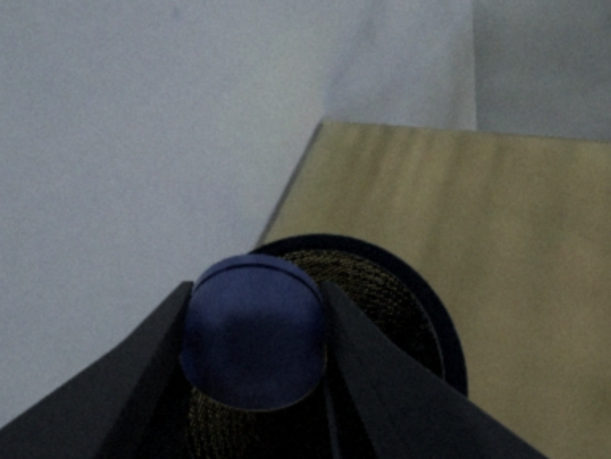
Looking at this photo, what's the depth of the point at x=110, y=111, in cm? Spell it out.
eighteen centimetres
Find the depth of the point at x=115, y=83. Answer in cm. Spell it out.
eighteen centimetres
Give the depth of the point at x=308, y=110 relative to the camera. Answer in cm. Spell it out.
thirty-three centimetres
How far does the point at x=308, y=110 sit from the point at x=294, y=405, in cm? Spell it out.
twenty centimetres
